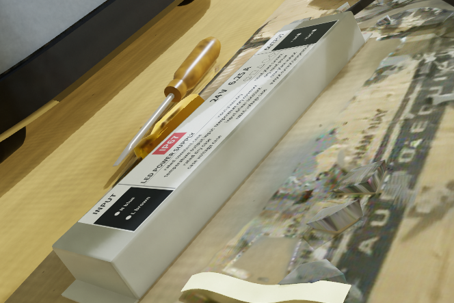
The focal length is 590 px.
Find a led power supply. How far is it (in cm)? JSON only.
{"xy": [187, 159], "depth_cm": 33.1}
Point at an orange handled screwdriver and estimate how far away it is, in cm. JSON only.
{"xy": [176, 87], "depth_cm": 51.7}
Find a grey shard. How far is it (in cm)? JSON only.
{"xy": [321, 269], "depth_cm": 23.3}
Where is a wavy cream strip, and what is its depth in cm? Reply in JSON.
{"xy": [278, 294], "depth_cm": 23.9}
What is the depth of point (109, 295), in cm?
30.1
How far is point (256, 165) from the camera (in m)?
0.342
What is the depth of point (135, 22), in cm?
64.8
